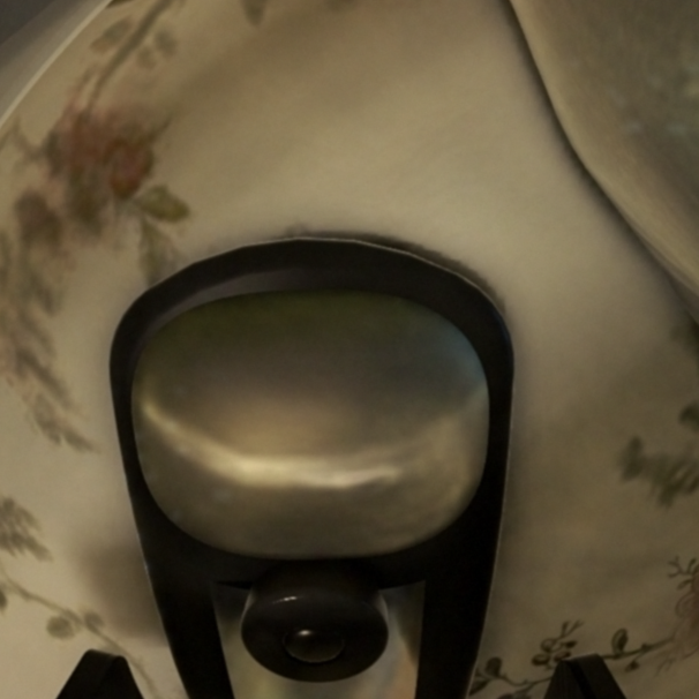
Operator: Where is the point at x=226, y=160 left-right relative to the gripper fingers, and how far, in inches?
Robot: Left: 0.7 inches.
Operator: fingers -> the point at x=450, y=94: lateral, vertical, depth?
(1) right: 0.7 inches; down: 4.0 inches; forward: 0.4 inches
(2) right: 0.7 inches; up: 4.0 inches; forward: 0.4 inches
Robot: 2
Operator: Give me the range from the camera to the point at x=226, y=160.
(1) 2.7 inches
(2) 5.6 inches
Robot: 1
